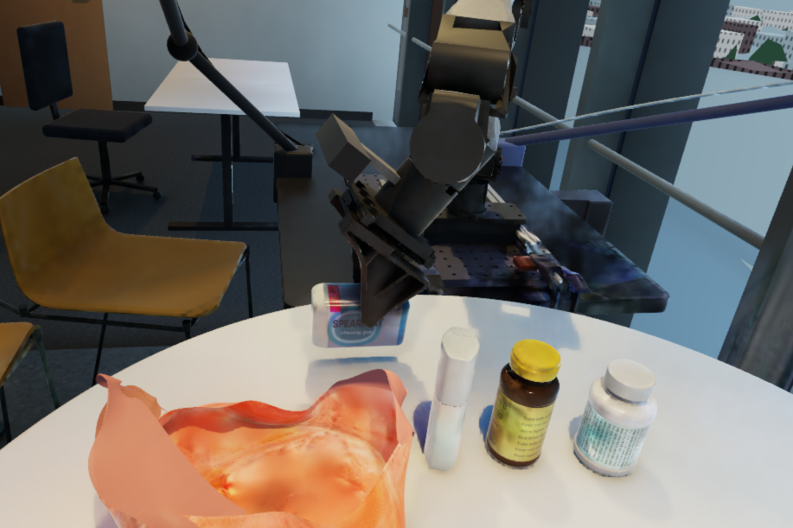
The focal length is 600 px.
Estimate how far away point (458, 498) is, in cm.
48.8
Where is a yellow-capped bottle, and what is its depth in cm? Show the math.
Position in the image: (515, 429)
Opposite edges: (493, 409), (548, 425)
Span in pixels = √((548 - 493)² + (425 - 409)²) = 57 px
Actual span ≈ 4.7 cm
Distance from the camera = focal length · actual span / span in pixels = 600 · 4.7 / 57 = 49.5 cm
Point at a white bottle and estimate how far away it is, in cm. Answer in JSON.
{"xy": [622, 419], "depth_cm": 49.4}
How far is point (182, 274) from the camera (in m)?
1.49
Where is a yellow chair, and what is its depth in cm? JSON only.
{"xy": [2, 341], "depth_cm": 117.5}
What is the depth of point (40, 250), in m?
1.35
